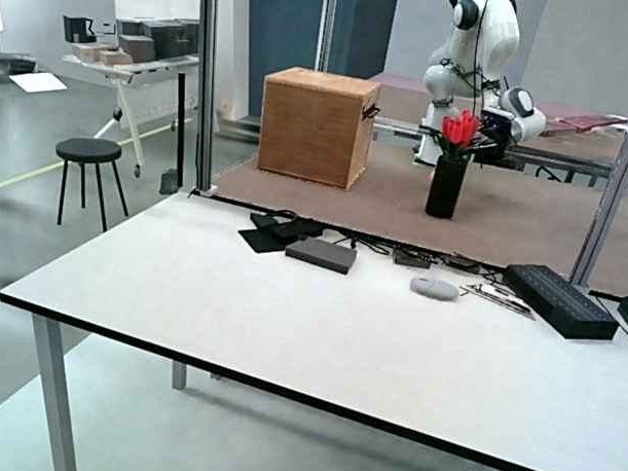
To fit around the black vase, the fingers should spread 0.10 meters.
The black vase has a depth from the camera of 1.74 meters.
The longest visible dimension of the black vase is 0.20 meters.
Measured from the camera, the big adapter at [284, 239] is 1.49 meters away.
